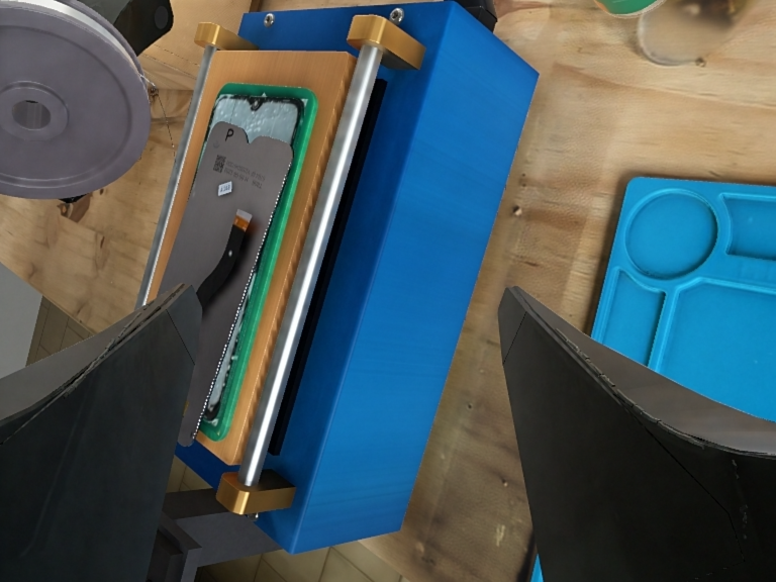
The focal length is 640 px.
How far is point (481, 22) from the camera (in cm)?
31.0
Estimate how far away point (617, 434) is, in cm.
8.8
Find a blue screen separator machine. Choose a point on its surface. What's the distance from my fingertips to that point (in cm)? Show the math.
Where the fingertips would meet: pixel (348, 279), depth ~ 14.5 cm
Blue screen separator machine: pixel (431, 202), depth ~ 30.6 cm
Forward = object depth - fingertip depth = 30.6 - 14.5 = 16.1 cm
Right of the fingertips ~ 3.0 cm
Down from the fingertips ~ -4.0 cm
Straight-line distance = sqrt(forward**2 + right**2 + down**2) = sqrt(16.1**2 + 3.0**2 + (-4.0)**2) = 16.9 cm
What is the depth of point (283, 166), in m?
0.290
